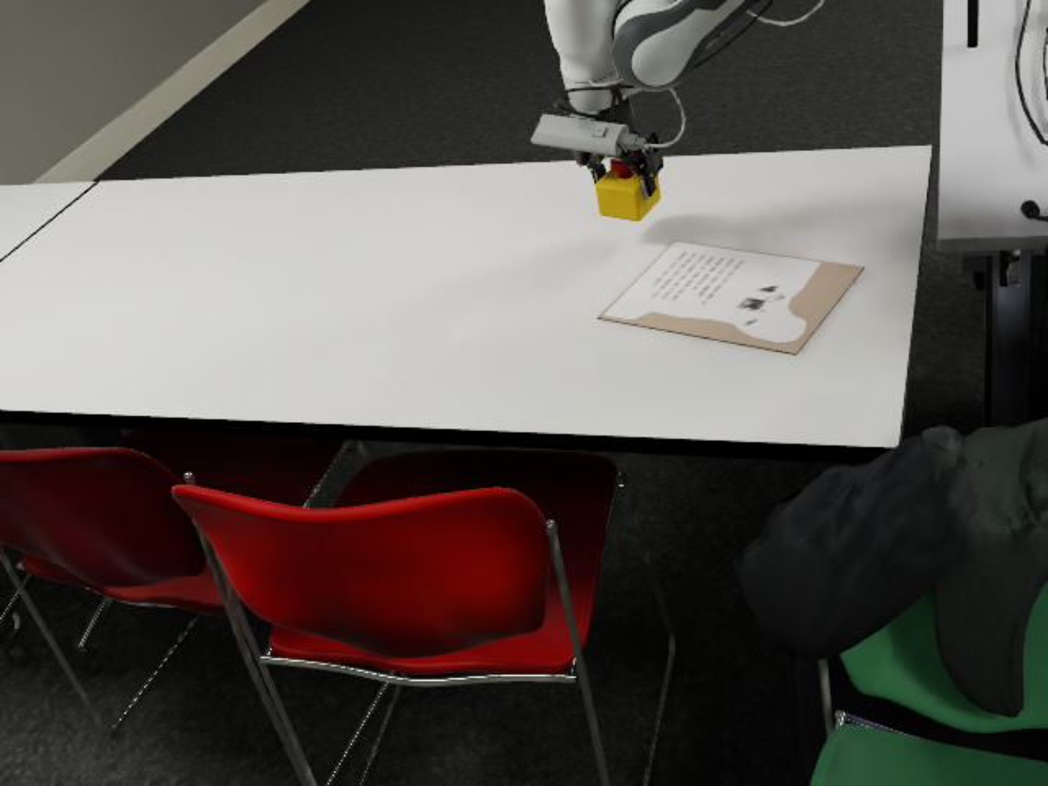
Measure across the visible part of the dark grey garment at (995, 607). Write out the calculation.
True size ≈ 30.5 cm
Endpoints: (985, 427), (1002, 715)
Size in pixels = √((1002 - 985)² + (715 - 427)²) = 289 px
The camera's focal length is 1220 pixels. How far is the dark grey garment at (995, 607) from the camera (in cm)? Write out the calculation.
Depth = focal length × true size / size in pixels = 1220 × 30.5 / 289 = 128.8 cm
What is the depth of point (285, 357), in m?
1.730
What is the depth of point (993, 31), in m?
2.139
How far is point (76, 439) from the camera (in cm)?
307.1
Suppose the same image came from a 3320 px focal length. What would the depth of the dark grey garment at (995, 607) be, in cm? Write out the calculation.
Depth = focal length × true size / size in pixels = 3320 × 30.5 / 289 = 350.4 cm
